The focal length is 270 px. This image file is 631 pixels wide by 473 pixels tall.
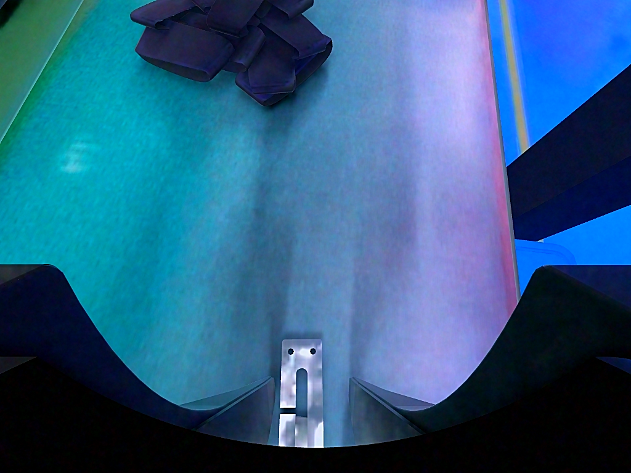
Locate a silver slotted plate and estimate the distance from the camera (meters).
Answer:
(288, 364), 0.124 meters

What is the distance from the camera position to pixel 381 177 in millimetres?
159

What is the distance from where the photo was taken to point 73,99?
0.173 m

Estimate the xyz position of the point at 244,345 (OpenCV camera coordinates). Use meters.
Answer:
(-0.033, 0.051, 0.129)

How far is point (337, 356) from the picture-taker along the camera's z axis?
5.04 inches

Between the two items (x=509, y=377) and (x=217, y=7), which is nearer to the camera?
(x=509, y=377)

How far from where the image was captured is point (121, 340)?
0.422ft

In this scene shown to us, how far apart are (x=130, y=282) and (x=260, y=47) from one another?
0.151 meters

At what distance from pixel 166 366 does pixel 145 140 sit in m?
0.128

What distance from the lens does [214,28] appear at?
162mm

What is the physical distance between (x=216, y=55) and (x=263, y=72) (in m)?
0.027

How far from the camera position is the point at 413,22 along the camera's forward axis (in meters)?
0.201

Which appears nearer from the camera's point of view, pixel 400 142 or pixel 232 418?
pixel 232 418

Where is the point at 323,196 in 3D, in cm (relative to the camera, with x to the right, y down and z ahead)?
(0.5, -2.2, 15.4)

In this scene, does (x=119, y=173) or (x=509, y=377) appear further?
(x=119, y=173)

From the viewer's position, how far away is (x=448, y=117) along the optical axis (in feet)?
0.569

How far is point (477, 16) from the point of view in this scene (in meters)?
0.204

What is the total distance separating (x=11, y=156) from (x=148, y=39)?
106 mm
